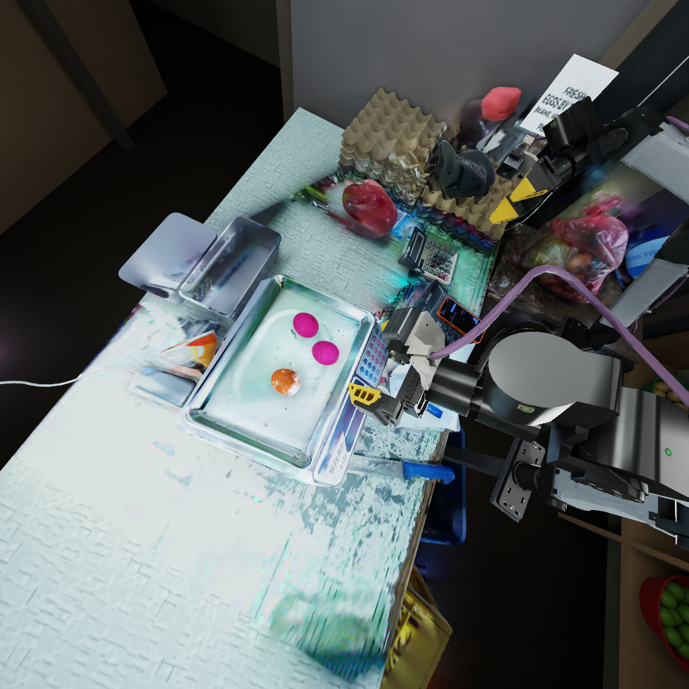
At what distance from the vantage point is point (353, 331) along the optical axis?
18.52 inches

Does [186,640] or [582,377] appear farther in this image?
[186,640]

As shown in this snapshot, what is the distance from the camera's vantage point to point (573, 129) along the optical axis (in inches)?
19.01

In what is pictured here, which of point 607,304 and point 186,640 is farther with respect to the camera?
point 607,304

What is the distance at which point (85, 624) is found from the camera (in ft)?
1.403

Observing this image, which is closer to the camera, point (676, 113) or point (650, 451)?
point (650, 451)

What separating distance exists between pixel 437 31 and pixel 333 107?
39.0 centimetres

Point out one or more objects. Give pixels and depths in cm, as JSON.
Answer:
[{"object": "grey rectangular container", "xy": [219, 272], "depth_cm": 64.0}, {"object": "orange egg", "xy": [289, 379], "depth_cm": 38.2}]

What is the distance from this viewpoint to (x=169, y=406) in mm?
528

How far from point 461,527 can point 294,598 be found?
0.883m

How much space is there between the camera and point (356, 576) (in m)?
0.516

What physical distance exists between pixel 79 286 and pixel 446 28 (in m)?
1.946

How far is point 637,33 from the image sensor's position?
1.704 feet

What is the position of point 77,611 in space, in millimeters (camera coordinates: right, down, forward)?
(-492, 492, 430)

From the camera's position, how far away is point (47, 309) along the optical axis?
1241mm

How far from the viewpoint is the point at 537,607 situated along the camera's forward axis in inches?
49.29

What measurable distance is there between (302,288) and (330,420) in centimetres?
25.6

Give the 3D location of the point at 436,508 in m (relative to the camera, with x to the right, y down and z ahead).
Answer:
(0.475, 0.847, 1.208)
